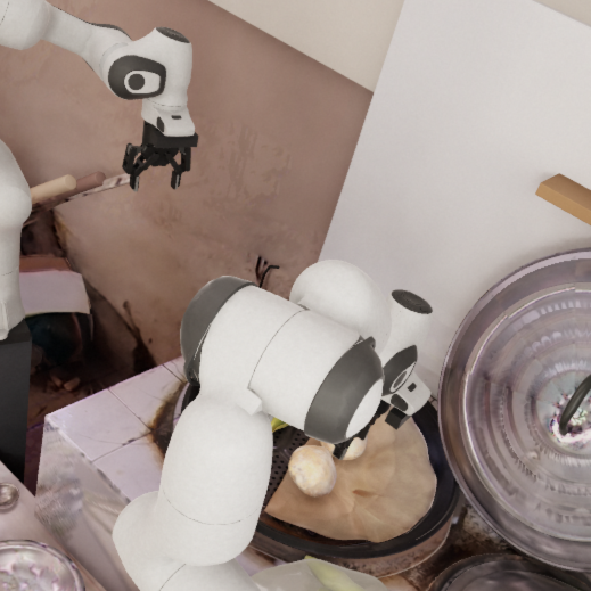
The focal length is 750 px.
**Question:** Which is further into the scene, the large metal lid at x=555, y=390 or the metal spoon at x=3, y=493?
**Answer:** Ranking the large metal lid at x=555, y=390 and the metal spoon at x=3, y=493 by depth, the farther comes out as the metal spoon.

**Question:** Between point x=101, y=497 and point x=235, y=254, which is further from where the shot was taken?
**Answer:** Between point x=101, y=497 and point x=235, y=254, the one that lies farther from the camera is point x=235, y=254.

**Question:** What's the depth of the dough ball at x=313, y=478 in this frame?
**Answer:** The distance between the lens and the dough ball at x=313, y=478 is 148 cm.

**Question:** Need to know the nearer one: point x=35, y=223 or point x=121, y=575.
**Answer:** Of point x=121, y=575 and point x=35, y=223, the one nearer the lens is point x=121, y=575.

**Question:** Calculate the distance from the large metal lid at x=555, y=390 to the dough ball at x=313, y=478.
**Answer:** The large metal lid at x=555, y=390 and the dough ball at x=313, y=478 are 50 cm apart.

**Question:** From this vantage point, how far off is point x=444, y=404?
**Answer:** The estimated depth of point x=444, y=404 from the camera is 159 cm.

